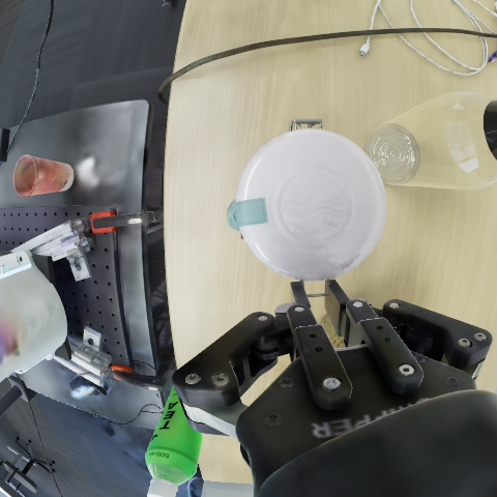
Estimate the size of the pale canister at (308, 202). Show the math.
Real size ≈ 9.1 cm
Opposite edges: (256, 150), (364, 258)
Size in pixels = sqrt((364 - 256)^2 + (258 - 150)^2) = 153 px
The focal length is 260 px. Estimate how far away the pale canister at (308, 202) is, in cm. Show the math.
Depth = focal length * real size / size in pixels = 260 * 9.1 / 153 = 15.5 cm
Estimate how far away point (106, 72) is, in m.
0.896
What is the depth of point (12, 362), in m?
0.187
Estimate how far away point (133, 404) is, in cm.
39.6
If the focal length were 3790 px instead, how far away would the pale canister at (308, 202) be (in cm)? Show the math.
Depth = focal length * real size / size in pixels = 3790 * 9.1 / 153 = 225.4 cm
